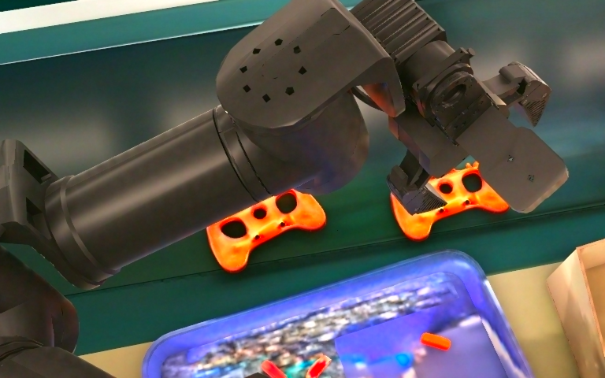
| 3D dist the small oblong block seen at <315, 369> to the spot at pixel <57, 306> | 36.2 centimeters |
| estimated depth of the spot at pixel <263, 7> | 109.1 centimeters |
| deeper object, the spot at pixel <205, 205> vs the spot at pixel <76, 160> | the spot at pixel <76, 160> |
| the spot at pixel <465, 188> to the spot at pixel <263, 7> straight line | 41.4 centimeters |
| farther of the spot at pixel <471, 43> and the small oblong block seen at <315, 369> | the spot at pixel <471, 43> |
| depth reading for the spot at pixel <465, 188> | 93.9 centimeters |
